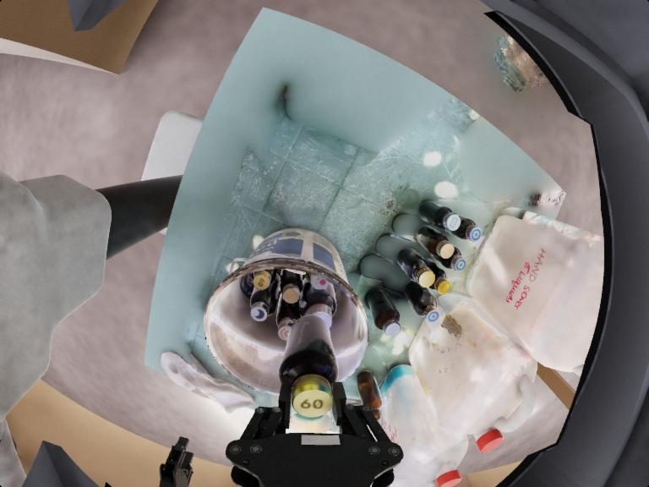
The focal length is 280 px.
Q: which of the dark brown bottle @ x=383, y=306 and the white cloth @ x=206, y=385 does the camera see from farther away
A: the white cloth
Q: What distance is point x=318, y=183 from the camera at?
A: roughly 50.2 centimetres
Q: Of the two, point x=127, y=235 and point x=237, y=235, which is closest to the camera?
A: point x=127, y=235
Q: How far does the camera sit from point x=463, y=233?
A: roughly 46.2 centimetres
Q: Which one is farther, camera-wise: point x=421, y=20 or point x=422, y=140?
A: point x=421, y=20
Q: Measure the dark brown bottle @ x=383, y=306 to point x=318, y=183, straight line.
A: roughly 25.6 centimetres
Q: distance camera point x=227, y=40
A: roughly 100.2 centimetres
